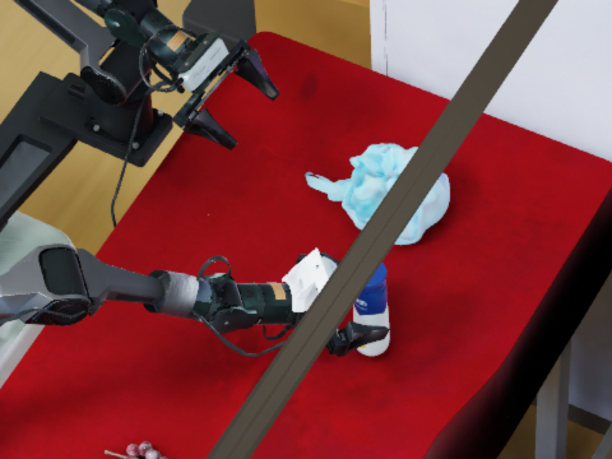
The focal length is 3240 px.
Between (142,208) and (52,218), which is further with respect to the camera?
(52,218)

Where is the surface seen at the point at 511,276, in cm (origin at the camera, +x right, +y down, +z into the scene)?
(29.4, 6.6, 463.6)

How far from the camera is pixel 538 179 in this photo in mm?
4740

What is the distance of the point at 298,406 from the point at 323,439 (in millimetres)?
65

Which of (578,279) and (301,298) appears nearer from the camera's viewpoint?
(301,298)

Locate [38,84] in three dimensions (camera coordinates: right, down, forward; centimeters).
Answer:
(-39.8, -21.5, 482.3)

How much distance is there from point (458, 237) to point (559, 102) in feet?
0.841

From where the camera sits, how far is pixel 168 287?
431.6cm

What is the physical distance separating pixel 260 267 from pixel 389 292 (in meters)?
0.191

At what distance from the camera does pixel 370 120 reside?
4817mm

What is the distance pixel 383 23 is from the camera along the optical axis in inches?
189.68

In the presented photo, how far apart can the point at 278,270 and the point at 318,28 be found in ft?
3.491

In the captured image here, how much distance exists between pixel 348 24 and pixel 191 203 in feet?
3.123

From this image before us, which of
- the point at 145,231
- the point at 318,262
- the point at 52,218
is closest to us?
the point at 318,262

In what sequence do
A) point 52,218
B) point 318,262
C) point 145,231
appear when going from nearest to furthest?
point 318,262, point 145,231, point 52,218

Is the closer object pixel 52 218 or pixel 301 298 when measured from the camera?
pixel 301 298

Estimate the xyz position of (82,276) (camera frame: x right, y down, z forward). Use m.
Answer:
(-0.295, 0.061, 4.278)

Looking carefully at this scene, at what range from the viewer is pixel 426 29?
4775 millimetres

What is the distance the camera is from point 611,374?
5.213 meters

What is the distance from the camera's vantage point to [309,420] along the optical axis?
450.0 centimetres

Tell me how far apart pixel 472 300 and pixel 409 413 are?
0.213 m

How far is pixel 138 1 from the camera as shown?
4518 mm

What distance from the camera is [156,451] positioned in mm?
4430
